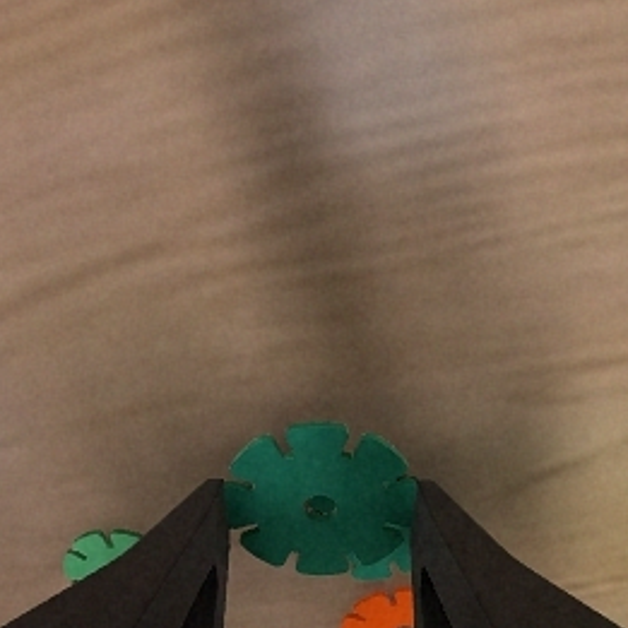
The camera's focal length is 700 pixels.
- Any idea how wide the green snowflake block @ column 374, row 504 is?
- 3 cm
